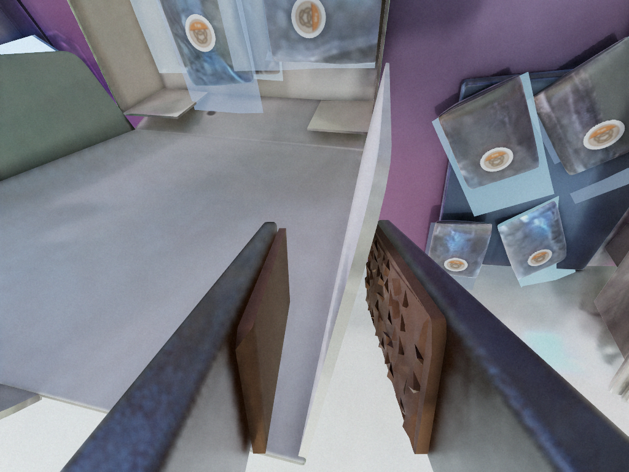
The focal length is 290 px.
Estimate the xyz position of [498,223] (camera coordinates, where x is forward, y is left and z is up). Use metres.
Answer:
(0.441, -0.279, 0.019)

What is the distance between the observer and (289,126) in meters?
0.362

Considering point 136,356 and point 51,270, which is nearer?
point 136,356

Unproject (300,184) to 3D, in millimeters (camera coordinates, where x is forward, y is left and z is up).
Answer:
(252, 13, 45)

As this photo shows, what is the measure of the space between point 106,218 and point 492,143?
39.0 cm

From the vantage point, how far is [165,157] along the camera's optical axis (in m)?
0.298

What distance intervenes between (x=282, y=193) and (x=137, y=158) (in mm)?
168

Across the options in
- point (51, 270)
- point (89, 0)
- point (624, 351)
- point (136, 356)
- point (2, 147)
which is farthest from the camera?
point (624, 351)

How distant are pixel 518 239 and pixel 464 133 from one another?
193 mm

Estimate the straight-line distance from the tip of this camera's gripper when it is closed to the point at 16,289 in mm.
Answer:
166

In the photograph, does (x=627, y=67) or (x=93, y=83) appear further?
(x=93, y=83)

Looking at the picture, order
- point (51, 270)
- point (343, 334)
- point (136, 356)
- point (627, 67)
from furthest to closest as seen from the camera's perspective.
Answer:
1. point (627, 67)
2. point (51, 270)
3. point (136, 356)
4. point (343, 334)

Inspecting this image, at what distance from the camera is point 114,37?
33.6 cm

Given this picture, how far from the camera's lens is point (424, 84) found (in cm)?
35.5

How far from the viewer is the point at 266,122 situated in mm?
370

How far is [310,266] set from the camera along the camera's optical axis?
0.543ft

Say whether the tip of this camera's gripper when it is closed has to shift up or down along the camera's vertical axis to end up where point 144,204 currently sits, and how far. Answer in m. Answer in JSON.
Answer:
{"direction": "up", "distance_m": 0.032}

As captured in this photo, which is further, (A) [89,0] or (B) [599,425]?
(A) [89,0]

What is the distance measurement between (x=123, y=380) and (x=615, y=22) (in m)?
0.484

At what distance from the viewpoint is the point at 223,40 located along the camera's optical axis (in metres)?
0.320

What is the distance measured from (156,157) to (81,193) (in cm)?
8.5

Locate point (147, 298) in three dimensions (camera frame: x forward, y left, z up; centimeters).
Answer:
(14.4, 8.3, -3.1)

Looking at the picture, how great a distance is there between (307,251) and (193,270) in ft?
0.214

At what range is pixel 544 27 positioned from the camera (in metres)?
0.296

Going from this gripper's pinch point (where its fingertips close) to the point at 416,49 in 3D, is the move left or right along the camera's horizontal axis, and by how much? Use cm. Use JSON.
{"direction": "right", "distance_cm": 11.2}

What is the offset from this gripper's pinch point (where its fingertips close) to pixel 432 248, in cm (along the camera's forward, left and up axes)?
(37.9, -18.5, -1.2)

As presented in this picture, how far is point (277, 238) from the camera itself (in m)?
0.074
